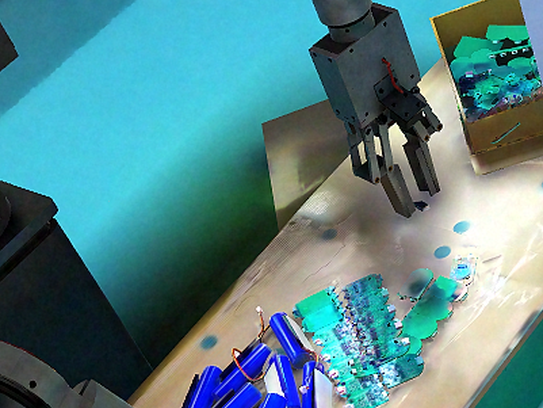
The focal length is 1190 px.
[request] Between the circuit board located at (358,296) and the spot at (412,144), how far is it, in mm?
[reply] About 164 mm
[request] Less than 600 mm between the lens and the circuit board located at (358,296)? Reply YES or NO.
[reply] NO
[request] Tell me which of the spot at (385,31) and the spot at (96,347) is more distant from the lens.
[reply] The spot at (96,347)
